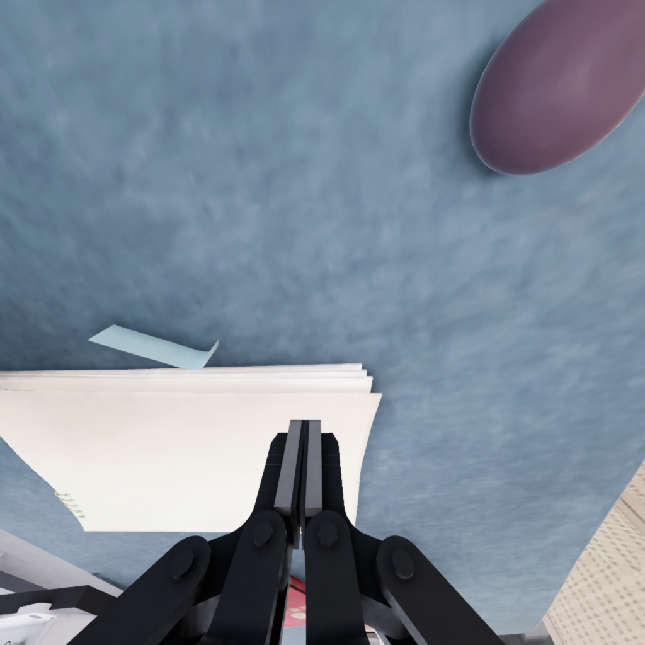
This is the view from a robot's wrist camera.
1. Which side of the fingers is the point at column 332, row 370 on, and how far over in mm?
14 millimeters to the right
2. Calculate the tool-frame translation, excluding approach, that aligns the gripper with the light blue bent strip at column 164, row 351. [mm]
92 millimeters to the left; 17 millimeters up
3. The point at column 598, row 43 - up or down from the gripper's centerline in the wrist image?
Up
4. I'm trying to aim at the point at column 535, row 169 — tell me the sideways and up/down shift. [mm]
84 millimeters to the right; 108 millimeters up
5. Could you work out how far sideways the hand must move to line up with the point at column 598, row 43 in mm?
79 millimeters to the right
